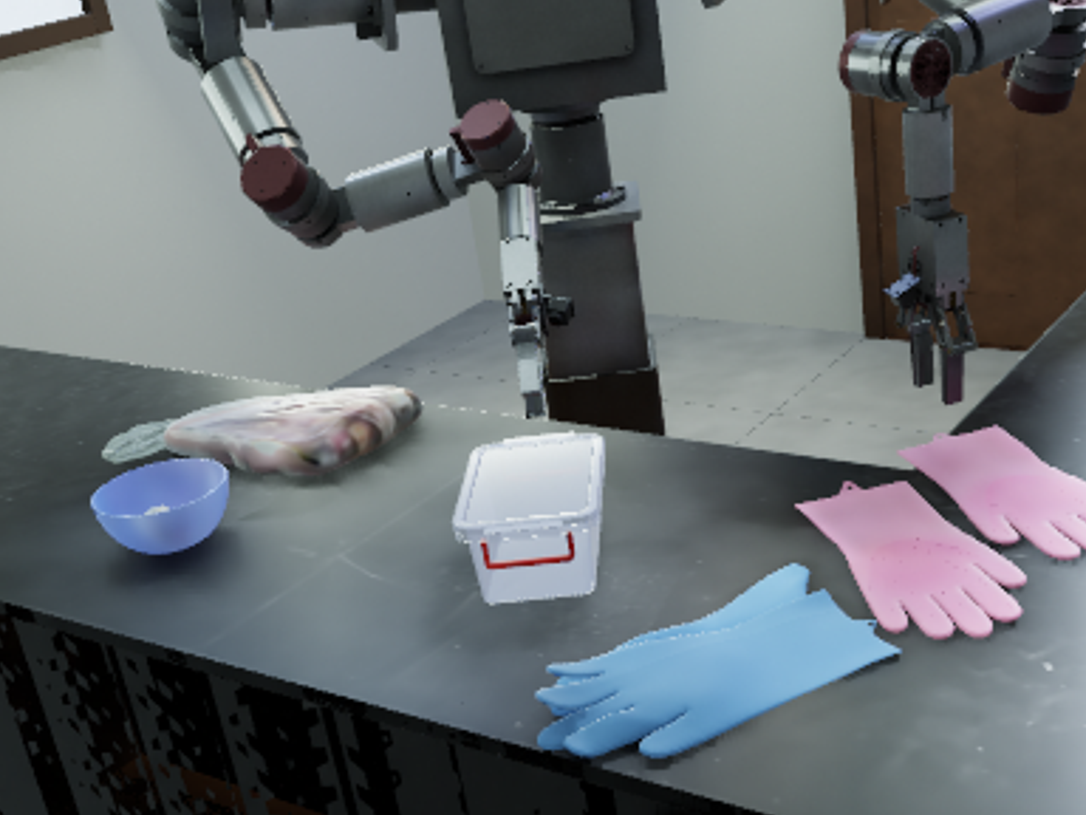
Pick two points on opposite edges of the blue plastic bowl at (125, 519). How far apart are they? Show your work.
Real size ≈ 13.9 cm
Edge pixels: (105, 527), (228, 485)
Size in the image = sqrt((228 - 105)^2 + (527 - 485)^2) = 130 px
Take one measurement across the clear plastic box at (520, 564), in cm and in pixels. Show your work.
Real size ≈ 12.3 cm
Edge pixels: (475, 571), (599, 554)
Size in the image = sqrt((599 - 475)^2 + (571 - 554)^2) = 125 px
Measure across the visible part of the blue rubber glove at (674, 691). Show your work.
Real size ≈ 31.3 cm
Edge pixels: (545, 728), (876, 636)
Size in the image = sqrt((876 - 545)^2 + (728 - 636)^2) = 344 px
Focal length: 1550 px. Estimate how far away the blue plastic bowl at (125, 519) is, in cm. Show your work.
Depth = focal length * real size / size in the image = 1550 * 13.9 / 130 = 165.7 cm
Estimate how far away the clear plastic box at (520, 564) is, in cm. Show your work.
Depth = focal length * real size / size in the image = 1550 * 12.3 / 125 = 152.5 cm
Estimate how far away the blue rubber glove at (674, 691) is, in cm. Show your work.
Depth = focal length * real size / size in the image = 1550 * 31.3 / 344 = 141.0 cm
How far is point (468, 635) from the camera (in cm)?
149.8
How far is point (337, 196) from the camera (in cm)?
190.7
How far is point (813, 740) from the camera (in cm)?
127.0
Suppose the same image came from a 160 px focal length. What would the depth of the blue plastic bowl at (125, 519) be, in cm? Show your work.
Depth = focal length * real size / size in the image = 160 * 13.9 / 130 = 17.1 cm
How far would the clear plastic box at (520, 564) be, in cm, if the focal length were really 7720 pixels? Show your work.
Depth = focal length * real size / size in the image = 7720 * 12.3 / 125 = 759.6 cm
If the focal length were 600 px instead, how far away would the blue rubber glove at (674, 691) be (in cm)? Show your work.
Depth = focal length * real size / size in the image = 600 * 31.3 / 344 = 54.6 cm
